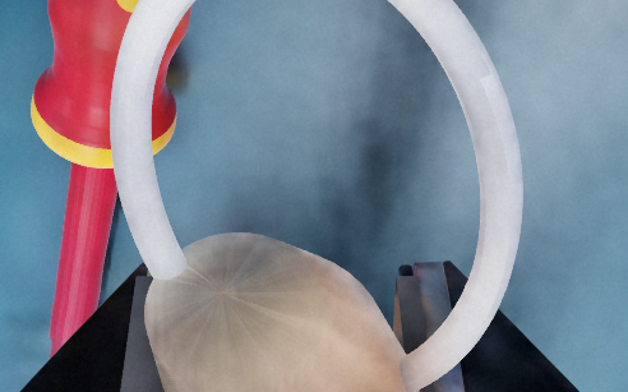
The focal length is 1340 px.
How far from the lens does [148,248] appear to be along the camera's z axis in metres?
0.102

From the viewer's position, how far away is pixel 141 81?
92 millimetres

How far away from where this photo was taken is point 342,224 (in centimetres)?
25.8

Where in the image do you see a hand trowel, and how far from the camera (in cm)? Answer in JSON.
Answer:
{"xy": [304, 381], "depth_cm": 9.9}

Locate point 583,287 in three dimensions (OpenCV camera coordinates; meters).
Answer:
(0.051, 0.017, 0.254)

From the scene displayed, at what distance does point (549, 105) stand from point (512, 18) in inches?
0.70

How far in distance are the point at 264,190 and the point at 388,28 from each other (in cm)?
4.4

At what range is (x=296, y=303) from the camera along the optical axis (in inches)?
4.03

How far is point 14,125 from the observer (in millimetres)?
262

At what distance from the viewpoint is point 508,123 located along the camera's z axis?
90 millimetres

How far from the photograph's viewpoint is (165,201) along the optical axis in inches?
10.42

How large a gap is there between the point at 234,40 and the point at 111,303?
0.382ft

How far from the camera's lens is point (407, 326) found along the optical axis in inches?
5.00

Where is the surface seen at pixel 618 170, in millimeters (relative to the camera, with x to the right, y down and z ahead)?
(54, -4, 237)
